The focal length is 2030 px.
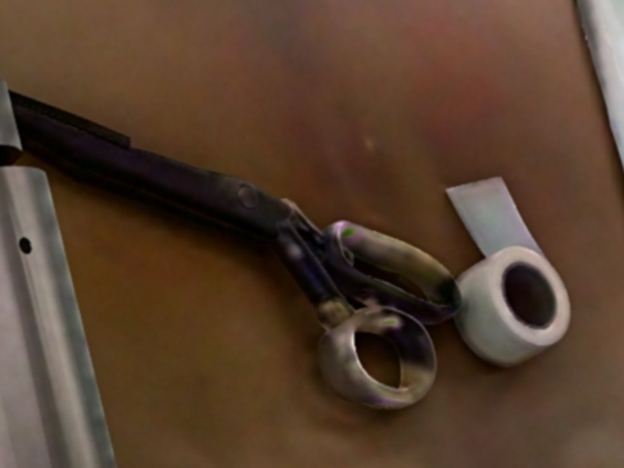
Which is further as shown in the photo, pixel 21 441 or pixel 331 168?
pixel 331 168

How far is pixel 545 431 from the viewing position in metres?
1.052

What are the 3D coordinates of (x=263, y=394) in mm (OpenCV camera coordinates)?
(-22, 75, 955)

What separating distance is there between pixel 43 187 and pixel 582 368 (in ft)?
2.077

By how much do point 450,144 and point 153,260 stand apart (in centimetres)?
21.9

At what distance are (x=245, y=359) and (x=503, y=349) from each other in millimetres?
149

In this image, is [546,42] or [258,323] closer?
[258,323]

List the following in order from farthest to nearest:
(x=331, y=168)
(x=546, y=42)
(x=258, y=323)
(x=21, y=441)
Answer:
(x=546, y=42) → (x=331, y=168) → (x=258, y=323) → (x=21, y=441)

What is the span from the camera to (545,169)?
1135 mm

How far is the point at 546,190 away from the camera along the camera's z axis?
44.43 inches

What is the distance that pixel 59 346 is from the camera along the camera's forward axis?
1.581ft

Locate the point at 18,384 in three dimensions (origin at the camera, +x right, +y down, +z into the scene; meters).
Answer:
(-0.067, 0.034, 0.471)

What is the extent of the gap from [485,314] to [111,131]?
0.712ft

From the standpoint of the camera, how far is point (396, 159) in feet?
3.507

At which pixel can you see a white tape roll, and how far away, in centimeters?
(487, 310), 102.5 centimeters

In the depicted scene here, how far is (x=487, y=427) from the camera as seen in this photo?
3.378ft

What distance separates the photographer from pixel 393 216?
3.449 feet

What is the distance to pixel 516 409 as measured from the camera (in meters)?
1.047
